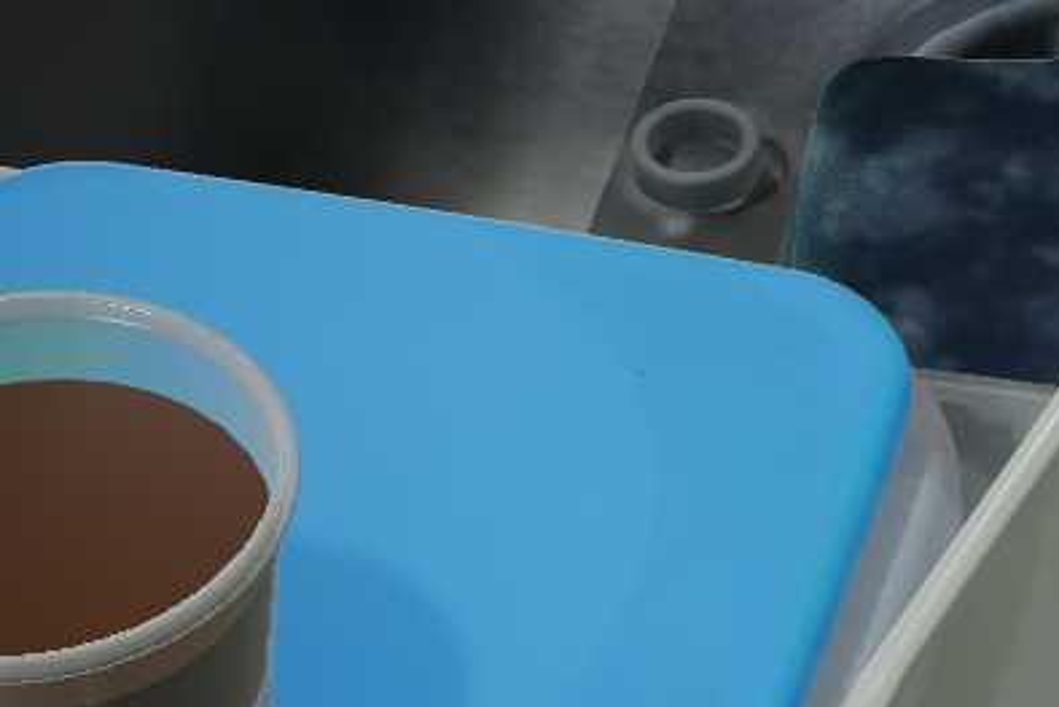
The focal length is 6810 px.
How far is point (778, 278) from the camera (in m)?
0.893
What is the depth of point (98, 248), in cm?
90.3
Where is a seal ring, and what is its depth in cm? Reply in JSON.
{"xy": [654, 125], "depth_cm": 114.6}
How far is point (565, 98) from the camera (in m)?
1.160
